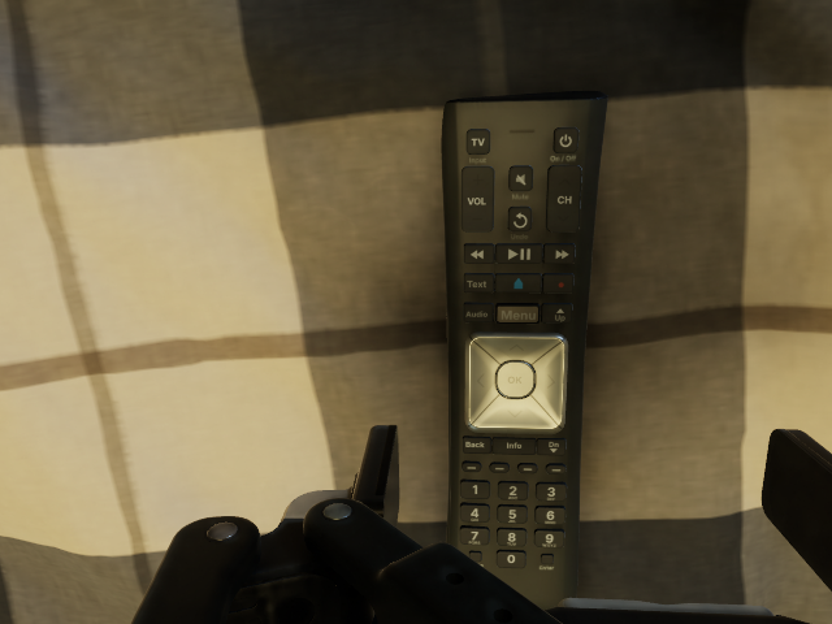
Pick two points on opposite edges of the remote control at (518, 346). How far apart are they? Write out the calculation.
Physical span: about 4.6 cm
Edge pixels: (447, 342), (584, 351)
Span in pixels = sqrt((584 - 447)^2 + (351 - 342)^2) = 137 px
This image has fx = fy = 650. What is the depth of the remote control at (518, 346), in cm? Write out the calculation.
Depth = focal length * physical span / span in pixels = 650 * 4.6 / 137 = 21.8 cm
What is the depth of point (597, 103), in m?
0.198
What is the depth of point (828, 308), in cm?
21.7
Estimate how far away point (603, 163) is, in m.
0.208
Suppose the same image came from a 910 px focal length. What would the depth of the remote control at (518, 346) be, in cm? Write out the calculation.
Depth = focal length * physical span / span in pixels = 910 * 4.6 / 137 = 30.6 cm
